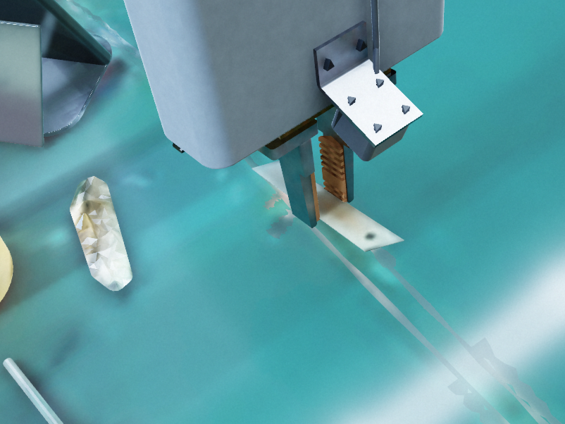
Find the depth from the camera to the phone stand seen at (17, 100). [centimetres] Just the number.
47.1
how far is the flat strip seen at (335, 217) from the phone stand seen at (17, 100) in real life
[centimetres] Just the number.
23.7
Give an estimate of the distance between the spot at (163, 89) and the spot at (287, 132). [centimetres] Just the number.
5.8
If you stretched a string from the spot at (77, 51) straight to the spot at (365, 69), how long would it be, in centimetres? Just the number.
26.8
